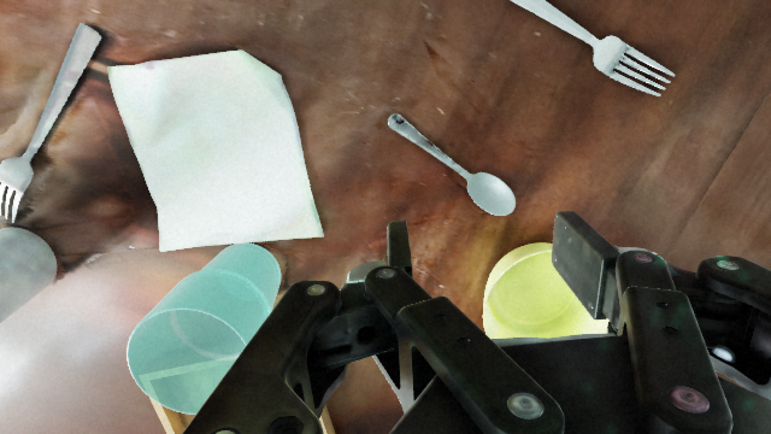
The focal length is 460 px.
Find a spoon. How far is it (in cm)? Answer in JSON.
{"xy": [477, 187], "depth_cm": 41.5}
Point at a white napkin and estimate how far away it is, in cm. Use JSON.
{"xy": [206, 191], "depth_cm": 41.4}
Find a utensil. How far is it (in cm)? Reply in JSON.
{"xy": [89, 41], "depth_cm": 37.2}
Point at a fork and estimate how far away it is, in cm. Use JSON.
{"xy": [613, 47], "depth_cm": 37.7}
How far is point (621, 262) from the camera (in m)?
0.122
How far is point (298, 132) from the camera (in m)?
0.397
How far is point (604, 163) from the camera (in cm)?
41.1
